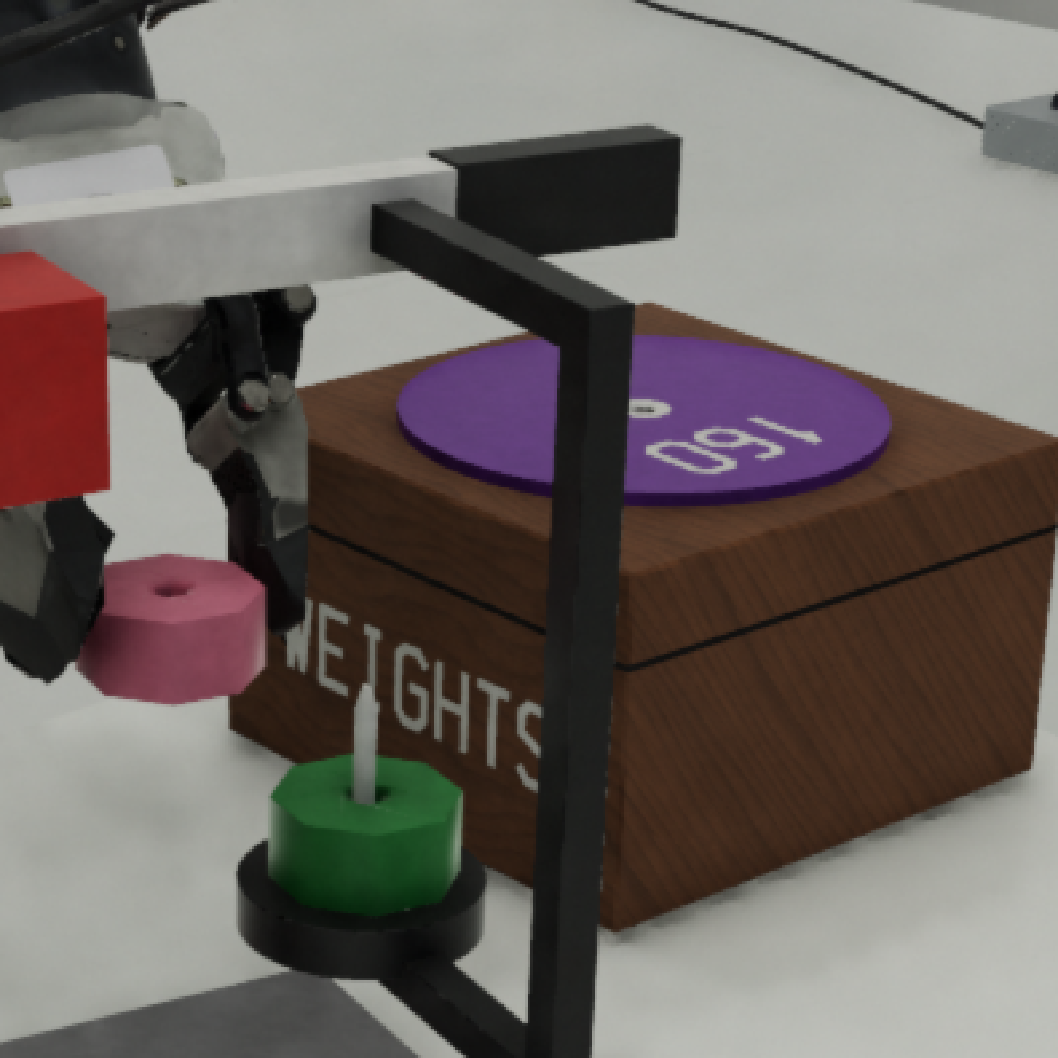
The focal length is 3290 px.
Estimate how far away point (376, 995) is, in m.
0.85
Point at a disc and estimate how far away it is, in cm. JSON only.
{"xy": [721, 408], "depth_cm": 93.8}
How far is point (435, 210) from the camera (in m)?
0.66
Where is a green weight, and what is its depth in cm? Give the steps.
Position in the image: (328, 845)
Edge pixels: (267, 834), (460, 834)
Apparent size = 460 - 267 = 193 px
Real size: about 4.2 cm
Distance from the camera = focal length * real size / apparent size = 3290 * 4.2 / 193 = 71.6 cm
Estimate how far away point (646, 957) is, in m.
0.87
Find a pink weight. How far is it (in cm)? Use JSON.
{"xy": [164, 646], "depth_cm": 72.6}
